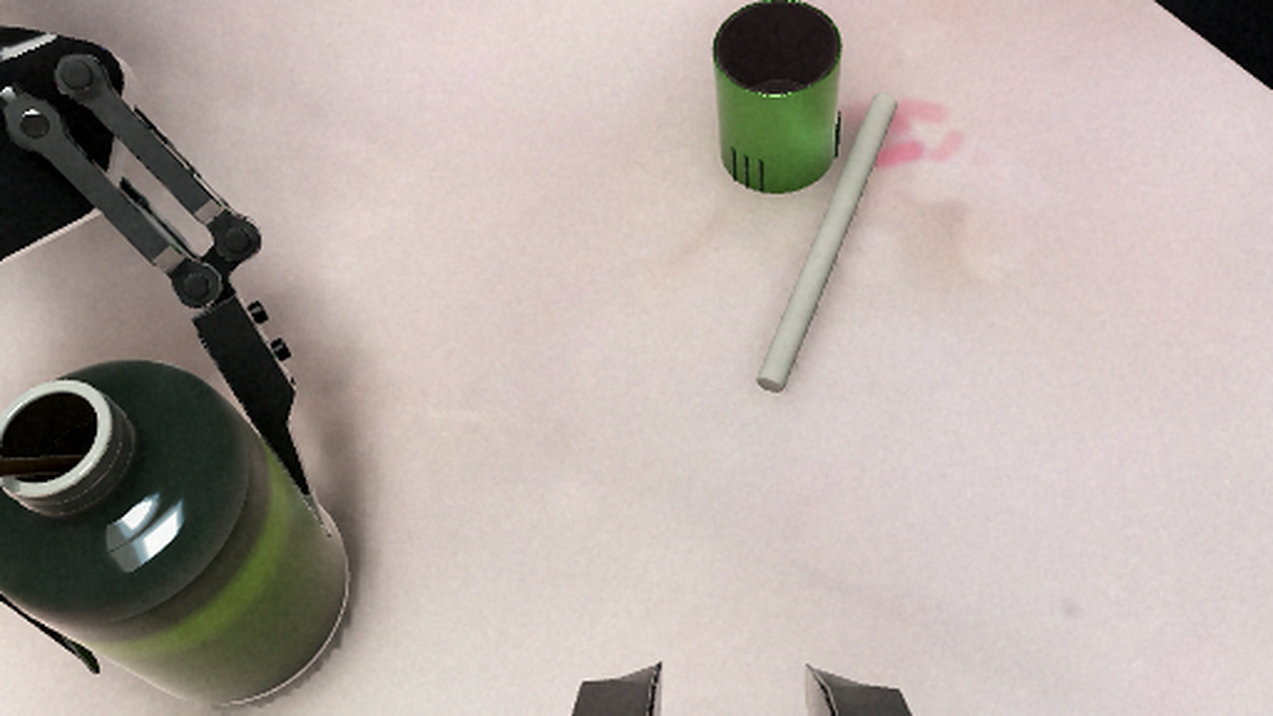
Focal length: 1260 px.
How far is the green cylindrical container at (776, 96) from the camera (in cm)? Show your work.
True size ≈ 3.4 cm
Endpoints: (716, 96), (839, 96)
Size in pixels = 839 - 716 = 123 px
Depth = focal length · true size / size in pixels = 1260 · 3.4 / 123 = 34.8 cm
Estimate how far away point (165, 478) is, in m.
0.25
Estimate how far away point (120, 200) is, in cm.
26.2
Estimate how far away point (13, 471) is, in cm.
23.5
